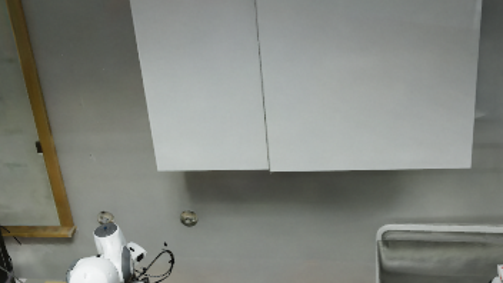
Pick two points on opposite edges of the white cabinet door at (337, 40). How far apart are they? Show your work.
Actual size: about 60.9 cm
Edge pixels: (258, 42), (479, 37)
Size in the image = sqrt((479 - 258)^2 + (42 - 37)^2) = 221 px
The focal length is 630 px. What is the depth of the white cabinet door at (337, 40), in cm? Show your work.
Depth = focal length * actual size / size in the image = 630 * 60.9 / 221 = 173.6 cm
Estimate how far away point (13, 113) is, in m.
2.534
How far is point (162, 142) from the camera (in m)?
2.099
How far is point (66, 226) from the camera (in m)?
2.718
